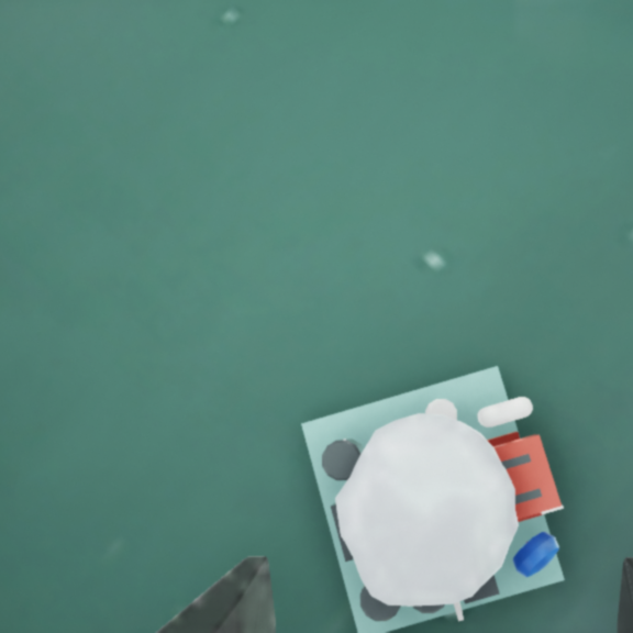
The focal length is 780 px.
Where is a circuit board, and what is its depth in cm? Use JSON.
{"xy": [387, 467], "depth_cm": 14.2}
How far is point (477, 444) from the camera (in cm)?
14.4
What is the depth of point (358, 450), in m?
0.151
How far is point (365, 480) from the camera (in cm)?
14.3
